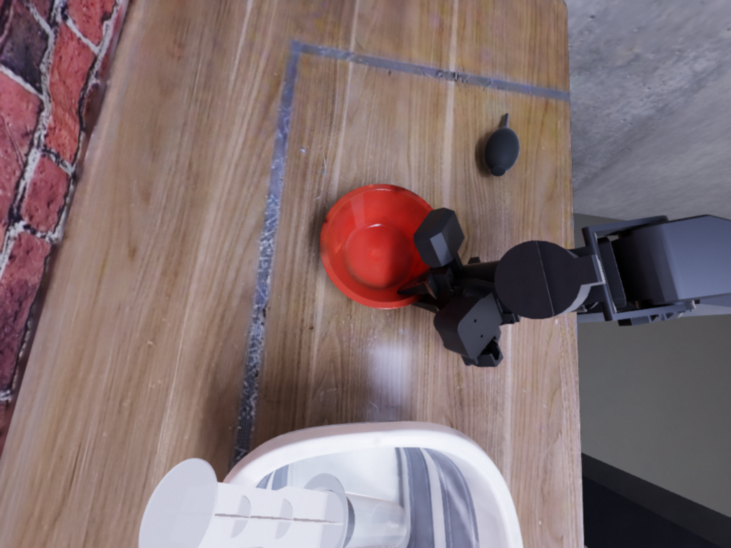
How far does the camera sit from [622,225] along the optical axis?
26.6cm

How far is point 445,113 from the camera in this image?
55.4 cm

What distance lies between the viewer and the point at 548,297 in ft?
0.768

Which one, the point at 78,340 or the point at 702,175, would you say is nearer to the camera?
the point at 78,340

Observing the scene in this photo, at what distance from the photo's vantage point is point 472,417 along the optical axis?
46.7 centimetres

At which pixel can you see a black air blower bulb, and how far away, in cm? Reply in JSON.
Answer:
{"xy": [505, 145], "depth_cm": 49.4}

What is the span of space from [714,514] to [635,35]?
0.956 metres

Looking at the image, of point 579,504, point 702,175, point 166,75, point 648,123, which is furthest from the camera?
point 702,175

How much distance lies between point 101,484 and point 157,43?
608 mm

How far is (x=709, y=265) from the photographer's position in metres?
0.244

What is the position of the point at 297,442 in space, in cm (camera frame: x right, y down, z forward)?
(-5.0, 12.5, 24.7)

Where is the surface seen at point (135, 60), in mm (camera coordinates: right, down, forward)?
(-342, -319, 498)

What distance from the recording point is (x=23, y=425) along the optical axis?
1.293ft

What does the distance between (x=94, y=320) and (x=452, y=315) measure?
1.449 ft

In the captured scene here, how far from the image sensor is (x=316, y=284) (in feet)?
1.548

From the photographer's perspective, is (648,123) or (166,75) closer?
(166,75)

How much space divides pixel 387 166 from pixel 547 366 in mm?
387

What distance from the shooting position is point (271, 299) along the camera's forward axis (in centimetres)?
46.0
